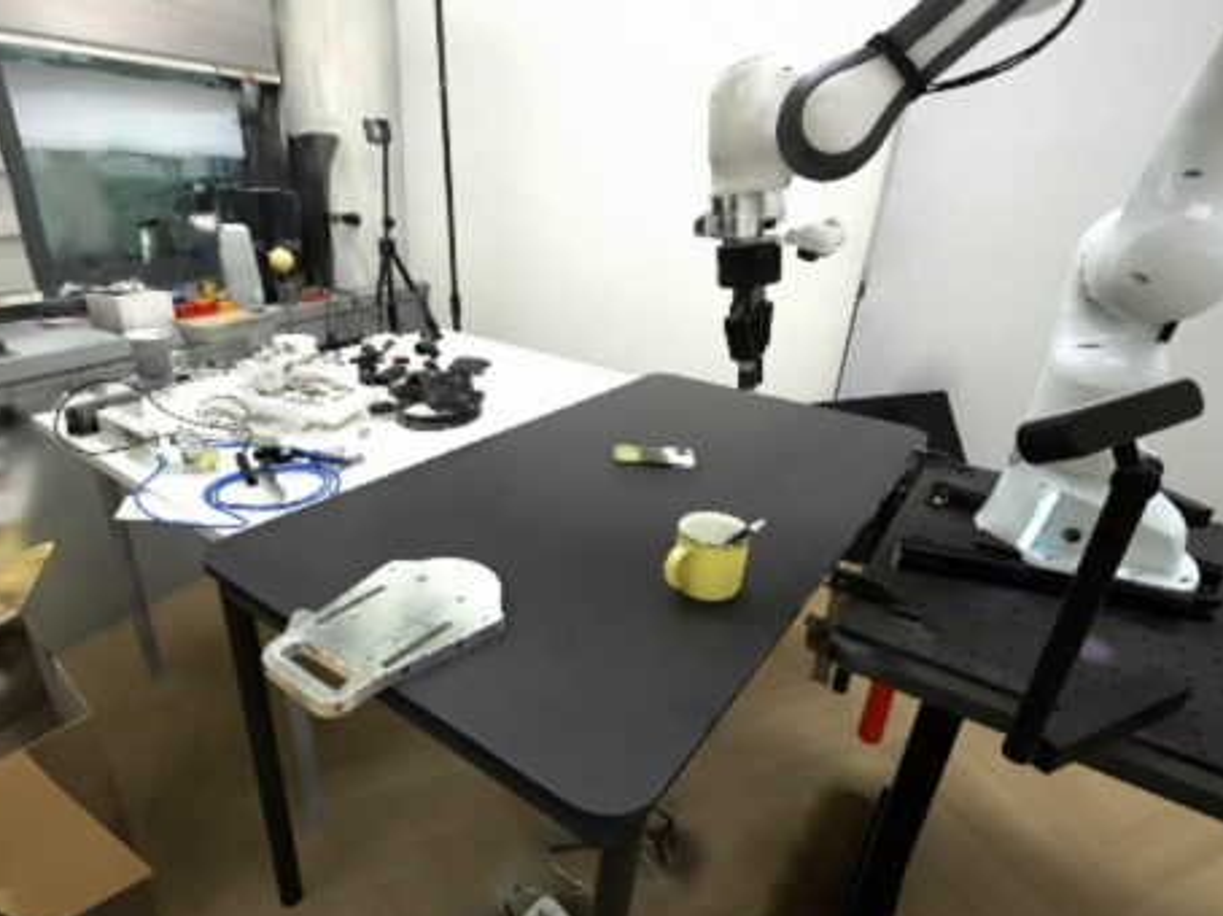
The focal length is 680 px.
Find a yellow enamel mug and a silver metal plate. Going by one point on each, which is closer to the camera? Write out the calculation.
Yellow enamel mug: pixel (715, 583), depth ≈ 84.9 cm
Silver metal plate: pixel (383, 645), depth ≈ 73.2 cm
Compare the depths: 73.2 < 84.9
Closer: silver metal plate
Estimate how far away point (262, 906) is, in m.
1.224
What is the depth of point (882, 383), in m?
2.208
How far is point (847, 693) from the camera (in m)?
1.805
